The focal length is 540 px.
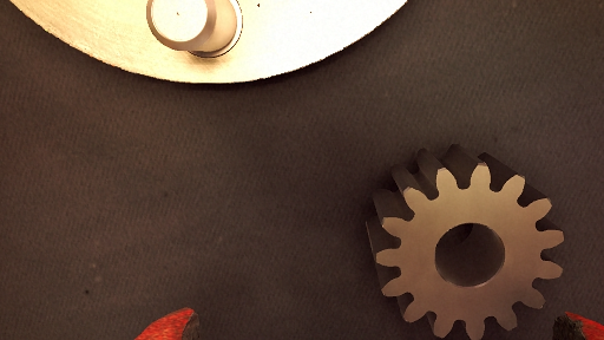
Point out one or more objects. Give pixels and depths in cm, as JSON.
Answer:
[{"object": "planetary gear", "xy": [426, 270], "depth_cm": 12.2}]

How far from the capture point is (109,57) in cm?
13.2

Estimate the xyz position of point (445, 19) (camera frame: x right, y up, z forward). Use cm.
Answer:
(3.6, 3.8, 13.4)

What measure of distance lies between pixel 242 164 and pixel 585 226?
9.4 cm

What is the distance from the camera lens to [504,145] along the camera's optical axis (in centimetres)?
14.0

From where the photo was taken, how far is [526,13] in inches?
5.23

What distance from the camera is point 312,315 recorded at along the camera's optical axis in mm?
153

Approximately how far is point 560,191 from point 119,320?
0.128 meters

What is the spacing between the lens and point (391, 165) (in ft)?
0.468

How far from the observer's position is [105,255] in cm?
15.2

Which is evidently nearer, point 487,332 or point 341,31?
point 341,31

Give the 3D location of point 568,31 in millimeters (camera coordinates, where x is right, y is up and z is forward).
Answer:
(66, 35, 133)

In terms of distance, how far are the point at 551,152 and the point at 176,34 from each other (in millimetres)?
99

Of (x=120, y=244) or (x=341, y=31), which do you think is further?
(x=120, y=244)

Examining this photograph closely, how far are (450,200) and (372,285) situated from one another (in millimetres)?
43

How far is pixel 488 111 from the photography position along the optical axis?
138mm

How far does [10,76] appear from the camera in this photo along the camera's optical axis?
0.466 ft
